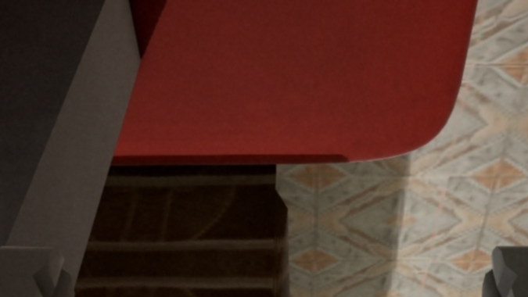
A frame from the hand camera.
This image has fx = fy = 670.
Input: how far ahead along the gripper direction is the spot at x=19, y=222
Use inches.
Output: 10.0 in
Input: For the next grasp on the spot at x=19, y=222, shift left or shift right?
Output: left
